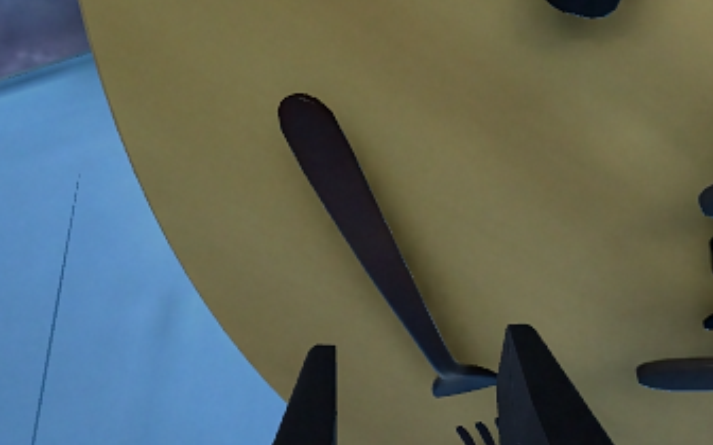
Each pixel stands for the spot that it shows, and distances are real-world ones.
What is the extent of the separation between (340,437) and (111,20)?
0.494 ft

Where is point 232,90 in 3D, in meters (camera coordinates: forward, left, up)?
(0.184, 0.024, 0.026)

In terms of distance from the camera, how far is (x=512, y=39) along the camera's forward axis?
175mm

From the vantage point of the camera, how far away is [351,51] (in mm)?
177

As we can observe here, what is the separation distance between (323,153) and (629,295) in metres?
0.088

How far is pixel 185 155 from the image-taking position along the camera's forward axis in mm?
196

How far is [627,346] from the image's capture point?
24.3 cm

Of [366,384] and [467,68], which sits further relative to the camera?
[366,384]

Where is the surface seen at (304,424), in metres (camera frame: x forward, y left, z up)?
(0.105, 0.006, -0.023)

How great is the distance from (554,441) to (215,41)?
0.108 metres

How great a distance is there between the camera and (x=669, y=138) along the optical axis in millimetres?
192

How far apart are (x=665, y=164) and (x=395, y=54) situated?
0.064m

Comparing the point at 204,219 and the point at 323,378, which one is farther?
the point at 204,219

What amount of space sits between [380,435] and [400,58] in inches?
5.33

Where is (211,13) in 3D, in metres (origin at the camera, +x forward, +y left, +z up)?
(0.171, 0.027, 0.038)

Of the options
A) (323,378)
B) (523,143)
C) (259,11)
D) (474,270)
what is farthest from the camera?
(474,270)

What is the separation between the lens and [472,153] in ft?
0.641

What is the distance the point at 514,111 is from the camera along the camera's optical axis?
0.187m

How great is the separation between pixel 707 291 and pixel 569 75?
7.8 centimetres

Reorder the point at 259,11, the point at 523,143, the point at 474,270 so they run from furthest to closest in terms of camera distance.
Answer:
the point at 474,270
the point at 523,143
the point at 259,11

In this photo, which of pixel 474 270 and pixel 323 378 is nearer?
pixel 323 378

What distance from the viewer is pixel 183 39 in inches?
6.89

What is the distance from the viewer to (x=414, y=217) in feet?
0.686
